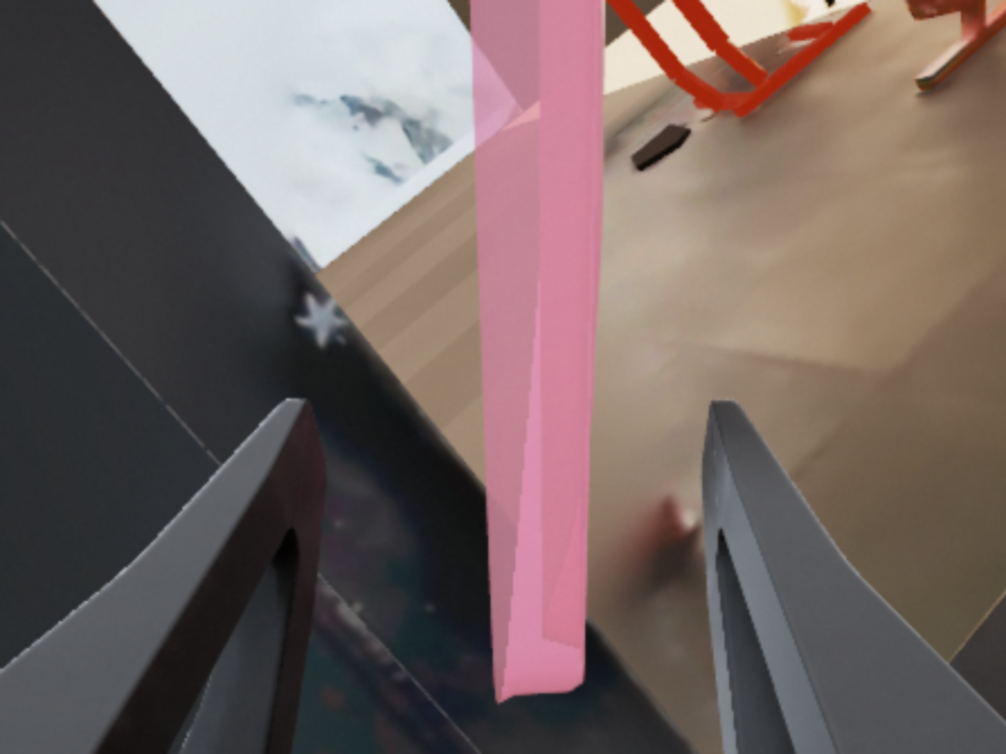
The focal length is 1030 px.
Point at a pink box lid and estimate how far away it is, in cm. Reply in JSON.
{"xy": [534, 356], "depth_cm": 14.6}
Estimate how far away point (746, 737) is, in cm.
11.0
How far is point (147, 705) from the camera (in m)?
0.08
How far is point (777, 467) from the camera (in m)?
0.11
